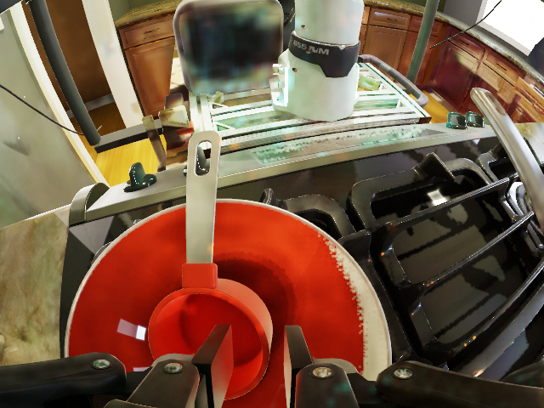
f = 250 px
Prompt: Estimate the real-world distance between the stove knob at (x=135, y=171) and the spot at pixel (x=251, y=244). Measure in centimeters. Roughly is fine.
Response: 22cm

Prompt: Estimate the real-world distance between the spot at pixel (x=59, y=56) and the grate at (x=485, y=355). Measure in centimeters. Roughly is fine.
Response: 70cm

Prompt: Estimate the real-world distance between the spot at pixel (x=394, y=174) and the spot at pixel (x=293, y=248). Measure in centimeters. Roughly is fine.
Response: 17cm

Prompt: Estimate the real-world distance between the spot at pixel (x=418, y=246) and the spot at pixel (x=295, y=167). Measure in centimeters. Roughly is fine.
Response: 15cm

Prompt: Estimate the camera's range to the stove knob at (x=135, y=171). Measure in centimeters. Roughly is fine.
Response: 27cm

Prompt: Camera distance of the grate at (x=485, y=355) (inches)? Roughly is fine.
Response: 5in

